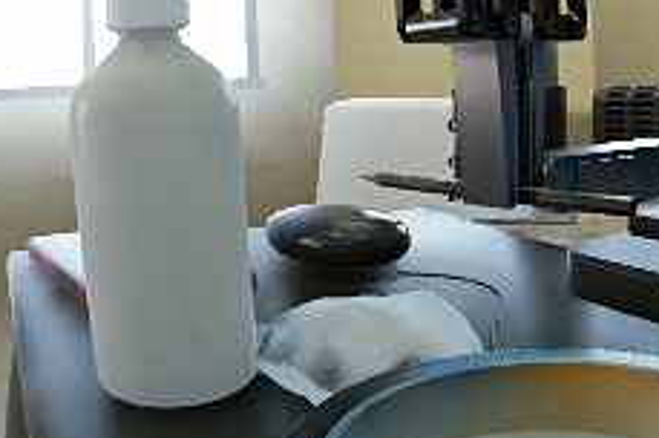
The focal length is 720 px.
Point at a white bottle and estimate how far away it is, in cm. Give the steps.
Location: (185, 105)
Opposite edges: (147, 26), (175, 405)
Size in pixels = √((175 − 147)² + (405 − 26)²) = 380 px
Actual size ≈ 12.4 cm
Depth = focal length × actual size ÷ size in pixels = 720 × 12.4 ÷ 380 = 23.5 cm
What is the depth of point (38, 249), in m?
0.416
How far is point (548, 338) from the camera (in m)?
0.271
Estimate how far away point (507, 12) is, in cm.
25.4
